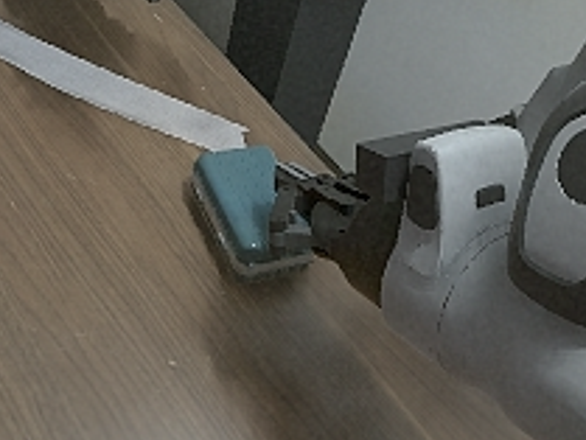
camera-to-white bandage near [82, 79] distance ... 67.5 cm
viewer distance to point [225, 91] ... 72.0 cm
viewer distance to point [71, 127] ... 63.0 cm
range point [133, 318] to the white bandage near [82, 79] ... 27.9 cm
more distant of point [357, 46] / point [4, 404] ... Point [357, 46]
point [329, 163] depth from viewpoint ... 202.9 cm
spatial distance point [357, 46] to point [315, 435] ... 140.0 cm
